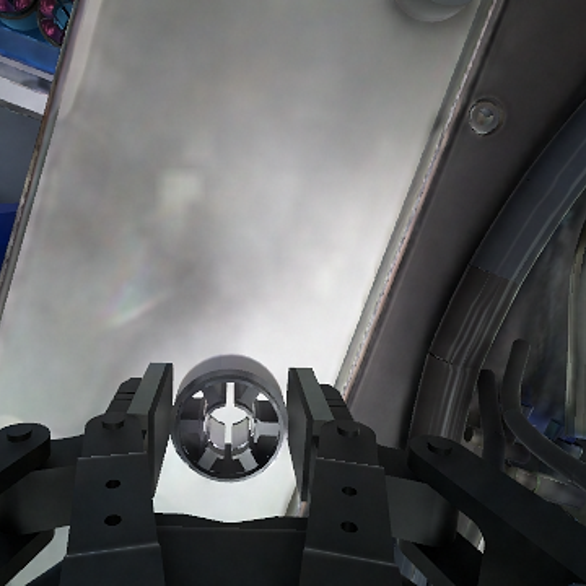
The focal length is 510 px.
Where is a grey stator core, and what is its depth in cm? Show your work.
Location: (267, 417)
Edge pixels: (228, 353), (228, 481)
Size in the image = 481 − 353 = 128 px
True size ≈ 3.8 cm
Depth = focal length × true size / size in the image = 510 × 3.8 / 128 = 15.1 cm
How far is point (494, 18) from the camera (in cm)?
19.5
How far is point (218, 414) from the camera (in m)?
0.230
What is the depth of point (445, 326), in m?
0.199
